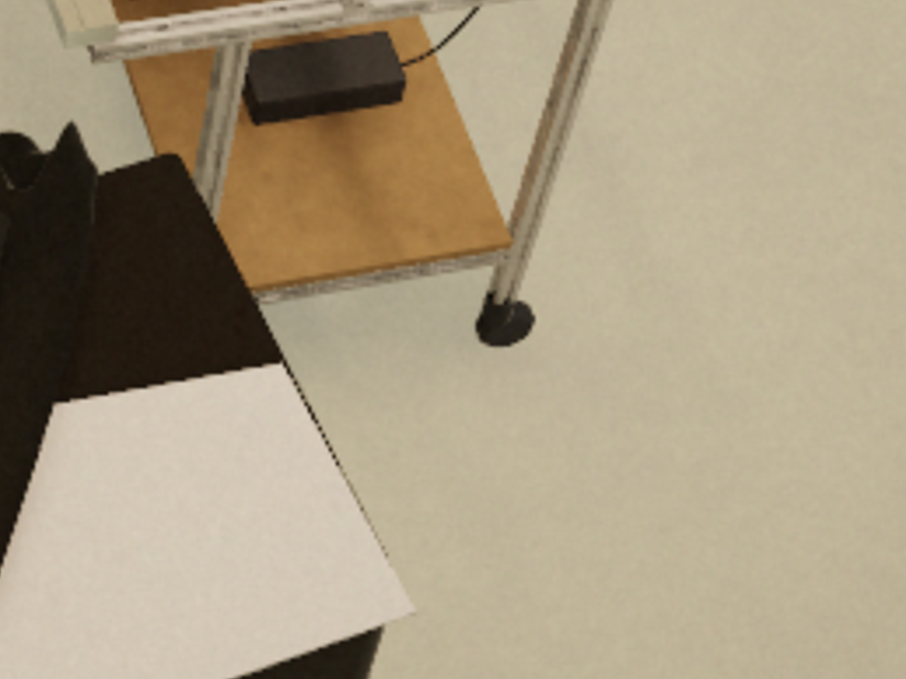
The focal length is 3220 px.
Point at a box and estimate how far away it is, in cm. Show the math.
Pixel: (166, 453)
Edge pixels: (35, 462), (405, 591)
Span in pixels = sqrt((405 - 35)^2 + (591 - 462)^2) = 392 px
True span: about 26.5 cm
Depth = focal length * true span / span in pixels = 3220 * 26.5 / 392 = 217.7 cm
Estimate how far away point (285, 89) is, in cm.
279.2
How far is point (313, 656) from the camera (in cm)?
216.4
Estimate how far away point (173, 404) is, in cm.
223.9
